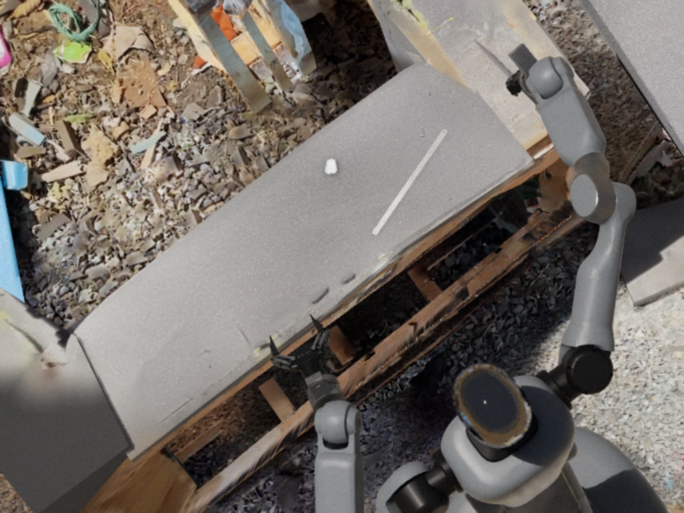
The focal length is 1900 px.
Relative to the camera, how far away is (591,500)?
4908 mm

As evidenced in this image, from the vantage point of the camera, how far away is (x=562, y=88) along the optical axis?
13.547 feet

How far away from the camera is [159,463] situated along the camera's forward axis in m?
4.639

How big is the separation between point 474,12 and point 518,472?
126.1 cm

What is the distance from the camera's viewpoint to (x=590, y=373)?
3937 millimetres

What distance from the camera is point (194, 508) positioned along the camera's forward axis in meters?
5.133

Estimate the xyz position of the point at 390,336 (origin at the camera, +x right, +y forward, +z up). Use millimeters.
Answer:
(129, 5041, -211)

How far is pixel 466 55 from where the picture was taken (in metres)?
4.570

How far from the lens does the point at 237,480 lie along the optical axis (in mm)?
5174

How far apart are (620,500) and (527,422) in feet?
4.330

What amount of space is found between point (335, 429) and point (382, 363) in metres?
1.023

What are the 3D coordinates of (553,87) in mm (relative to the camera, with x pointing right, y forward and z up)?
(460, 4144, 367)

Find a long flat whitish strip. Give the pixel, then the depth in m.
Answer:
[403, 191], 4.498 m

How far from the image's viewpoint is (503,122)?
4.509m

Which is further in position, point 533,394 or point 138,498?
point 138,498

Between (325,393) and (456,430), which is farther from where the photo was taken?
(325,393)

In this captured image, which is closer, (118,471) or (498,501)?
(498,501)

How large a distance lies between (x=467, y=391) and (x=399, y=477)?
1.222 ft
